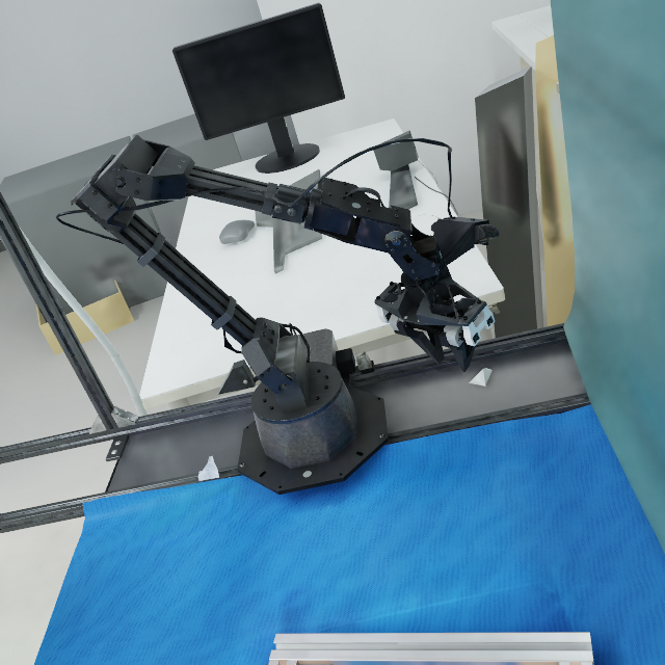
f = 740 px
How far away from the viewer does the spot at pixel (246, 91) sit? Use cm. A rough figure will do. Answer in a sentence.
In camera coordinates, the spot at pixel (246, 91) has a depth of 207 centimeters.
How far is it from the mouse at (234, 229) over to the spot at pixel (386, 634)? Use cm. A rough figure will do. Answer in a sentence.
The direct distance between the mouse at (234, 229) and the spot at pixel (386, 634) works out to 121 centimeters.
Looking at this photo, what's the depth of the spot at pixel (653, 149)? Use cm. A rough figure will do. Answer in a sentence.
Relative to the camera, the spot at pixel (653, 149) sits at a depth of 60 centimeters.
Where along the depth axis is the mouse at (234, 229), counting from the camera? Use cm. A rough figure will do. Answer in a sentence.
The mouse at (234, 229) is at a depth of 175 centimeters.
Looking at this photo, what's the depth of the spot at pixel (346, 407)? Use cm. A rough figure will do. Answer in a sentence.
Seen from the camera, the spot at pixel (346, 407) lies at a depth of 95 centimeters.
Tell me the distance between the camera and the spot at pixel (525, 531). Use cm. A rough figure will do. Answer in a sentence.
The depth of the spot at pixel (525, 531) is 81 centimeters.
Range to the spot at pixel (155, 434)? Use cm. A rough figure will do. Answer in a sentence.
The camera sees the spot at pixel (155, 434) at a depth of 115 centimeters.
Is the spot at pixel (372, 466) or the spot at pixel (386, 634) the nearer one? Answer in a sentence.
Of the spot at pixel (372, 466) and the spot at pixel (386, 634), the one in front from the camera's view is the spot at pixel (386, 634).
